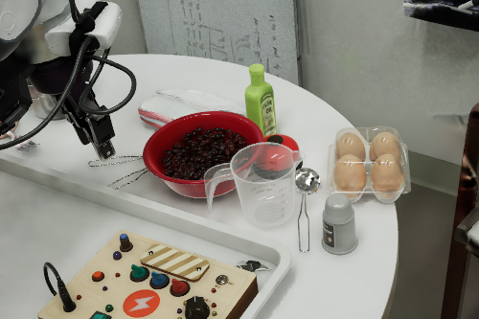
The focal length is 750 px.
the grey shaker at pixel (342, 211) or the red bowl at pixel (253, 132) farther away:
red bowl
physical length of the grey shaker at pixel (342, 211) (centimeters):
8
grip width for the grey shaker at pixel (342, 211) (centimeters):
4
